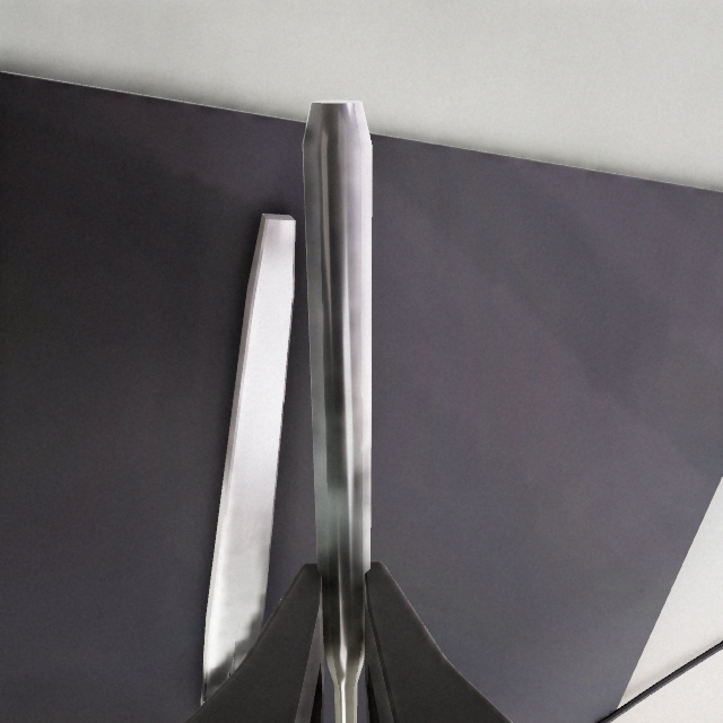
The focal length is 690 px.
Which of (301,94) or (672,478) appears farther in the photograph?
(672,478)

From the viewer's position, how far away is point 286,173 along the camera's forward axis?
13.5cm

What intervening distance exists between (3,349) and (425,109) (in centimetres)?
9.6

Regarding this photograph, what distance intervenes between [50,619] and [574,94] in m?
0.17

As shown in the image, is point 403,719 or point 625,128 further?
point 625,128

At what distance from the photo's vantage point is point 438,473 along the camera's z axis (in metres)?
0.18

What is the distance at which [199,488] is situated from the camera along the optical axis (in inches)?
6.26

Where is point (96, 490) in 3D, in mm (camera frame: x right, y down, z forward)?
(-58, 28, 151)

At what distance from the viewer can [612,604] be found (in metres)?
0.23

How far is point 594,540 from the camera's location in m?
0.21

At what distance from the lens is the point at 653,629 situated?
9.62 inches

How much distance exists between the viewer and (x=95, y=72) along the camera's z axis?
12.1cm

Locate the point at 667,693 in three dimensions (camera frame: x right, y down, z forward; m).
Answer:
(0.118, 0.128, 0.265)

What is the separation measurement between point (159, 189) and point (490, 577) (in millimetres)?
142

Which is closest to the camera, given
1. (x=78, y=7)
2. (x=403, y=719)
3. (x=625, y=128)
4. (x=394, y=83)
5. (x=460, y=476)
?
(x=403, y=719)

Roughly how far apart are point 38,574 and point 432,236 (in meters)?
0.12

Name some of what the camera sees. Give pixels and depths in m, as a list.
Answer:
- metal tweezers [229,609]: 0.168 m
- screwdriver [341,227]: 0.081 m
- mouse cable [678,672]: 0.255 m

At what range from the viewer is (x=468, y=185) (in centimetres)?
14.8
